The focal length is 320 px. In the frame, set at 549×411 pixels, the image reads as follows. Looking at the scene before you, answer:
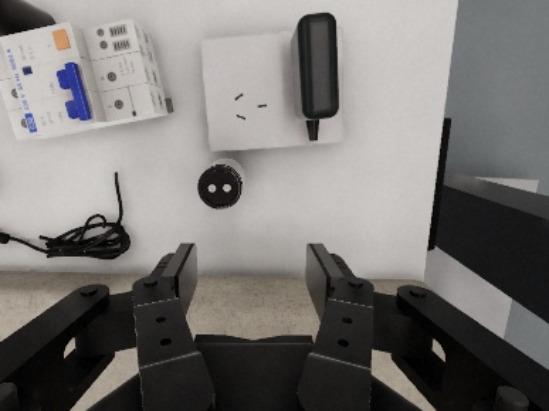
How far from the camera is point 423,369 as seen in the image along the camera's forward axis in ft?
0.343

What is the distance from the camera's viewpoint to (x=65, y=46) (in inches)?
6.88

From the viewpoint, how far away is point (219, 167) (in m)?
0.207

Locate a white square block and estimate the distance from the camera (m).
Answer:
(277,89), 0.221 m

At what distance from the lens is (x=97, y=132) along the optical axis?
241 millimetres

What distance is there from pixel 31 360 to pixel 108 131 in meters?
0.209

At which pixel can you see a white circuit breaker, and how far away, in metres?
(58, 80), 0.177 metres

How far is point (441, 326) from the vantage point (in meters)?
0.092

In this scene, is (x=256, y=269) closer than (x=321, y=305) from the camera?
No

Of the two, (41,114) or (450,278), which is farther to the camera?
(450,278)

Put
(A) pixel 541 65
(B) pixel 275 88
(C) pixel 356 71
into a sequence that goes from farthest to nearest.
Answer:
(A) pixel 541 65 > (C) pixel 356 71 > (B) pixel 275 88

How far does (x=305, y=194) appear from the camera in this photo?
10.44 inches

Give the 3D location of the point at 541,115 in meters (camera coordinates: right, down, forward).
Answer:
(0.764, -0.266, 0.992)

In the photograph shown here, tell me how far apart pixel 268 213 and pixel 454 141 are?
924 millimetres

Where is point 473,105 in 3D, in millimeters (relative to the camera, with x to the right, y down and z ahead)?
(568, -294, 971)

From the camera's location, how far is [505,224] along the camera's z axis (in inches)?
22.14

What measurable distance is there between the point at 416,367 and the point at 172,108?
0.716ft

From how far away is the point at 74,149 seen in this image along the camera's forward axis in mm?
243

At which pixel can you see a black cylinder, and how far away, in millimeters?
(213, 193), 212 millimeters

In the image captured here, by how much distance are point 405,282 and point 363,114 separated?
0.459 feet
